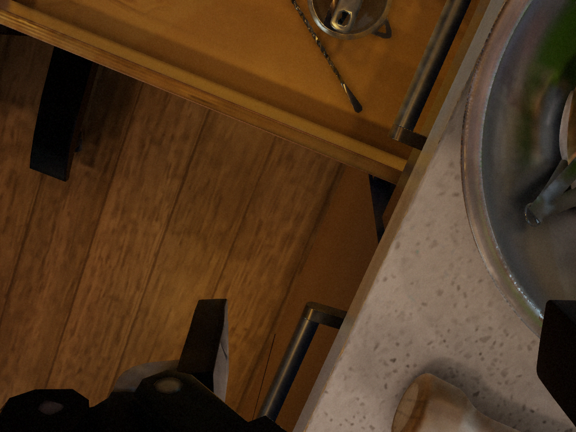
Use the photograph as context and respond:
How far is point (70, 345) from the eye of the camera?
1.38 metres

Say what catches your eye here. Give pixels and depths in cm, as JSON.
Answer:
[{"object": "bar spoon", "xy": [349, 93], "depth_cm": 60.2}]

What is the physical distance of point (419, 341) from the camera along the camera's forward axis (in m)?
0.33

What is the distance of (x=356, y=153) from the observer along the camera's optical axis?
1.738 feet

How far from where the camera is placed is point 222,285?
4.318ft

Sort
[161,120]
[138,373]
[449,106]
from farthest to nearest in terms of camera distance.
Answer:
[161,120] > [449,106] > [138,373]

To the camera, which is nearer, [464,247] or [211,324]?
[211,324]

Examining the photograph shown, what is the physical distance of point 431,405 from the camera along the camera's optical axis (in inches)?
11.87

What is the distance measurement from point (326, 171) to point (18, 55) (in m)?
0.64

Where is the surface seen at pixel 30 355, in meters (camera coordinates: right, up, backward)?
(-0.564, -0.305, -1.397)

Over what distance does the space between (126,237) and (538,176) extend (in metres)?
1.11

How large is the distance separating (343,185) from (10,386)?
0.92 m

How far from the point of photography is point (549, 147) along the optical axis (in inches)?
11.75

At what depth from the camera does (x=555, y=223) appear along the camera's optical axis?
0.972ft

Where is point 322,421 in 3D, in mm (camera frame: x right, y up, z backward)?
(19, -112, -348)

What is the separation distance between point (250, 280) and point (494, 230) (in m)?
1.07

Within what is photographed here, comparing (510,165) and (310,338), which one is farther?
(310,338)

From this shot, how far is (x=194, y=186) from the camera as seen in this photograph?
4.167 ft
